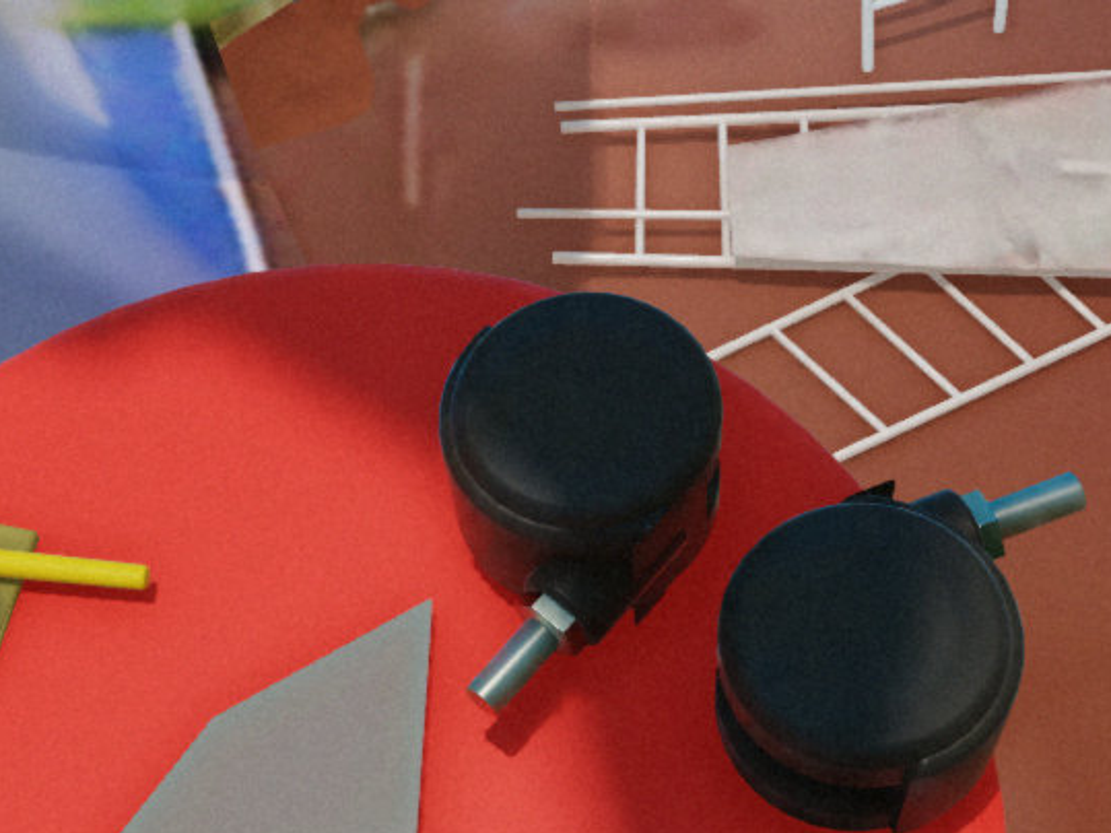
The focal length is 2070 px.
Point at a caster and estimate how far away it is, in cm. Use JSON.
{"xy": [557, 438], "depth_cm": 37.0}
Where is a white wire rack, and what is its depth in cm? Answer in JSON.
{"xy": [765, 330], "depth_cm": 94.2}
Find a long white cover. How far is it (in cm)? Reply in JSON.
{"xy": [928, 182], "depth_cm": 94.0}
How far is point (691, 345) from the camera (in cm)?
37.8
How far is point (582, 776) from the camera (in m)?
0.390
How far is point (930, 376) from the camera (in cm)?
92.7
